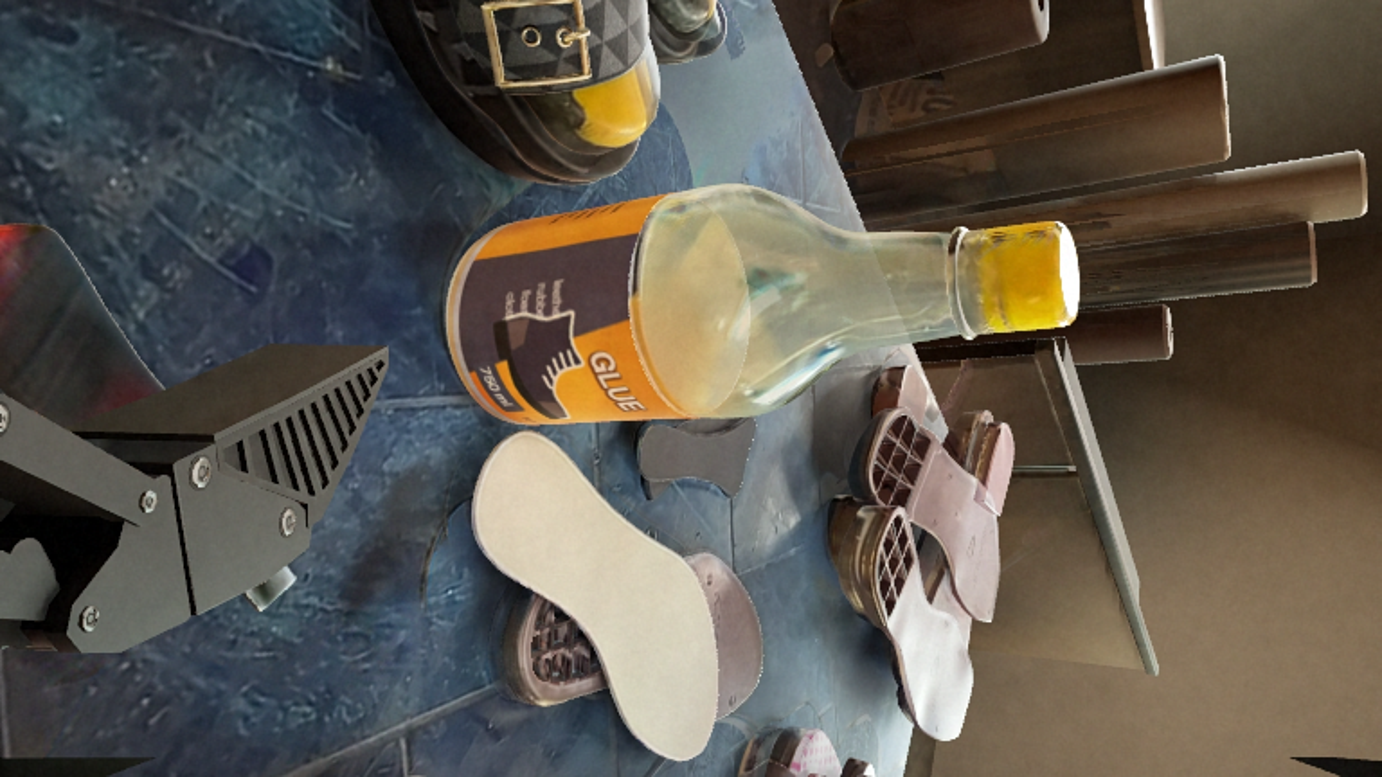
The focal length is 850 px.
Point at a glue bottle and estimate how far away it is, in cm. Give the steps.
Position in the image: (537, 321)
Endpoints: (699, 187), (718, 417)
Apparent size = sqrt((718 - 699)**2 + (417 - 187)**2) = 231 px
Physical size ~ 8.6 cm
Distance = focal length * physical size / apparent size = 850 * 8.6 / 231 = 31.6 cm
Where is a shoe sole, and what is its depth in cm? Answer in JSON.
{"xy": [551, 669], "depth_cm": 39.5}
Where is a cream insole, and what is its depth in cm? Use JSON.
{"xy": [573, 553], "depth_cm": 40.4}
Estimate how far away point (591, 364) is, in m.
0.323
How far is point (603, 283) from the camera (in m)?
0.314
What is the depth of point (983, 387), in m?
1.429
